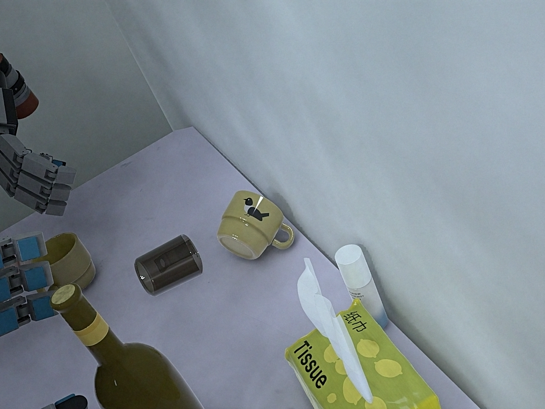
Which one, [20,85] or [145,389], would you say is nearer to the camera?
[145,389]

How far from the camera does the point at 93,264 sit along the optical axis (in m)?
1.080

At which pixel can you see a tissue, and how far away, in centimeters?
(307,283), 64.2 centimeters

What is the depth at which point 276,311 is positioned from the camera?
859 millimetres

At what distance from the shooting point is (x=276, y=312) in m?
0.857

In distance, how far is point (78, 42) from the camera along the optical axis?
159.5 centimetres

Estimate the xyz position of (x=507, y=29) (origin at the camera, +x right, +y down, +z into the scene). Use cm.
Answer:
(11.1, -8.3, 30.1)

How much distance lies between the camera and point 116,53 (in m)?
1.649

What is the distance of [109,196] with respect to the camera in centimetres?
128.1

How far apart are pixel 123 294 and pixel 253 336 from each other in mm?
275

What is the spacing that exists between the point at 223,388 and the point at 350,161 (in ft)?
1.157

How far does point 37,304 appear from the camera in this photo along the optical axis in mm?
665

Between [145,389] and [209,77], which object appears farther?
[209,77]

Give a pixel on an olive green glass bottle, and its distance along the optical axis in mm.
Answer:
[124,388], 616 mm

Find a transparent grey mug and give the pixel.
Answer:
(185, 260)

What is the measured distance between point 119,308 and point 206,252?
16.0cm

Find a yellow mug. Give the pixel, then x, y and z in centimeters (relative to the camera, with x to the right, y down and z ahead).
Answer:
(247, 212), at (-3.7, 1.1, 92.0)

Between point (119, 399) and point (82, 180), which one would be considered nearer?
point (119, 399)

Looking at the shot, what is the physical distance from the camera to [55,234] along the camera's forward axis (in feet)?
4.065

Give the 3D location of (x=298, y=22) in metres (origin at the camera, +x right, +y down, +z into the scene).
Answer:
(0.021, -0.151, 0.528)

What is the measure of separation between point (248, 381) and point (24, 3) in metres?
1.142
